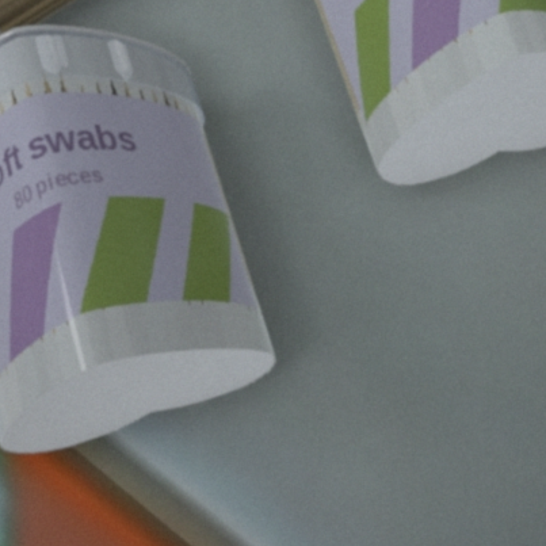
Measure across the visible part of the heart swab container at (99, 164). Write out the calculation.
True size: about 7.5 cm
Edge pixels: (36, 78), (142, 416)
Size in pixels = sqrt((142 - 36)^2 + (416 - 78)^2) = 354 px
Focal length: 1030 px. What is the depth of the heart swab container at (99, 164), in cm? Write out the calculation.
Depth = focal length * true size / size in pixels = 1030 * 7.5 / 354 = 21.8 cm
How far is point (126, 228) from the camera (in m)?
0.201
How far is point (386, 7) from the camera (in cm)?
22.6
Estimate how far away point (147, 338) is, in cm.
19.1
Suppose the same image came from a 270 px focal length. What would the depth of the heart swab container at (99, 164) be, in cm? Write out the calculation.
Depth = focal length * true size / size in pixels = 270 * 7.5 / 354 = 5.7 cm
